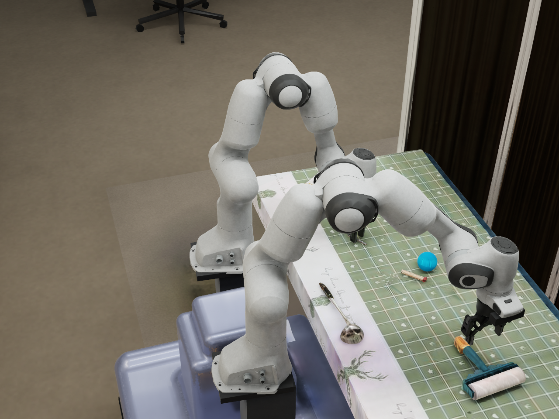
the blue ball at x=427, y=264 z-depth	2.6 m
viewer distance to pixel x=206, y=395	2.4 m
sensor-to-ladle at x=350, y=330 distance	2.4 m
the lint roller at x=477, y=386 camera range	2.2 m
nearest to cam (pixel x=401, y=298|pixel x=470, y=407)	Pixel x=470, y=407
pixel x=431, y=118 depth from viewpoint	3.5 m
